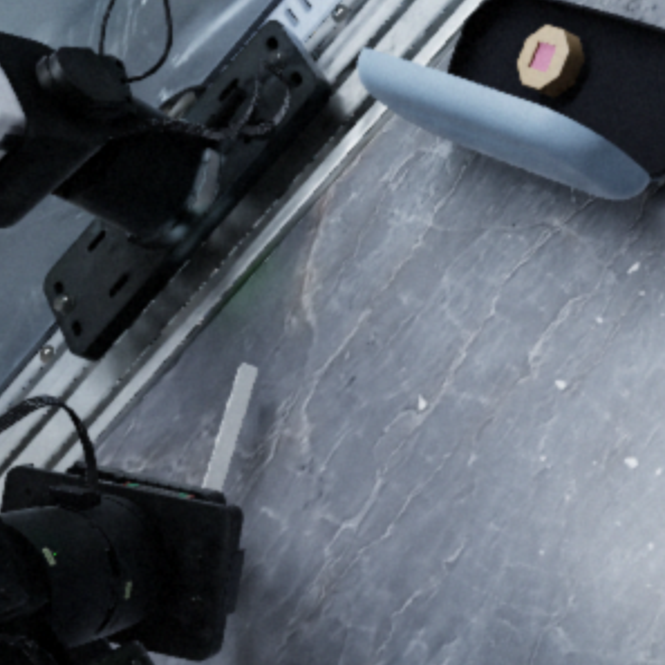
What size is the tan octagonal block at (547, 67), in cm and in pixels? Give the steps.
Physical size ≈ 3.1 cm
Endpoints: (538, 91), (563, 29)
Size in pixels = √((563 − 538)² + (91 − 29)²) = 67 px
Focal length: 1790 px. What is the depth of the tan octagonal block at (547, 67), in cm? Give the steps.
Distance from the camera = focal length × physical size / size in pixels = 1790 × 3.1 / 67 = 82.8 cm
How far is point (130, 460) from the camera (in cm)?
93.4
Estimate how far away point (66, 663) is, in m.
0.629
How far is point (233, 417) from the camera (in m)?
0.865
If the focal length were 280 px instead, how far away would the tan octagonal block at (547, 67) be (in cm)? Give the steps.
Distance from the camera = focal length × physical size / size in pixels = 280 × 3.1 / 67 = 13.0 cm
